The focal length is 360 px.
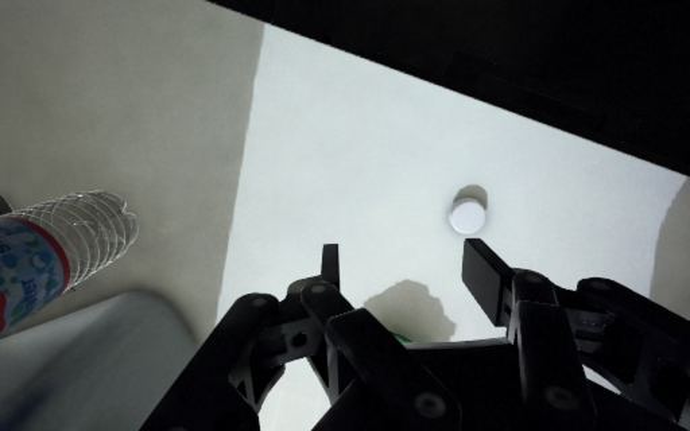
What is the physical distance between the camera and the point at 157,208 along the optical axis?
1.046 feet

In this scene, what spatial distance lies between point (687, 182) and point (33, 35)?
534mm

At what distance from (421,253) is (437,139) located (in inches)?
4.00

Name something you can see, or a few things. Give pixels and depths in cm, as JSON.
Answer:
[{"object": "clear plastic water bottle", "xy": [34, 275], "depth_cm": 21.3}, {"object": "small white cap", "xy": [473, 212], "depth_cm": 30.5}]

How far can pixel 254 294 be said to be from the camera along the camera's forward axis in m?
0.118

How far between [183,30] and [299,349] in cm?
26.3

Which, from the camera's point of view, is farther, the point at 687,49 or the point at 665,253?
the point at 687,49

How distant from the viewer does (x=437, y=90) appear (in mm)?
284

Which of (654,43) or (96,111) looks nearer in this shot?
(96,111)

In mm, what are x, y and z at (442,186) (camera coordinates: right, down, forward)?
(82, -24, 308)

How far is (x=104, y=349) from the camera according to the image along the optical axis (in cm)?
27.1

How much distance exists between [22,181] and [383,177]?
310 millimetres

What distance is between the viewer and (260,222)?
1.054 feet

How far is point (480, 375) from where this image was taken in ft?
0.282

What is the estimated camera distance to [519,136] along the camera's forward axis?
0.294 meters

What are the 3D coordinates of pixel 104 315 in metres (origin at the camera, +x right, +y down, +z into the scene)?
(-0.201, 0.084, 0.305)

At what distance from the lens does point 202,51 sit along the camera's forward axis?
27.8cm

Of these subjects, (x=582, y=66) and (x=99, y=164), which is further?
(x=582, y=66)
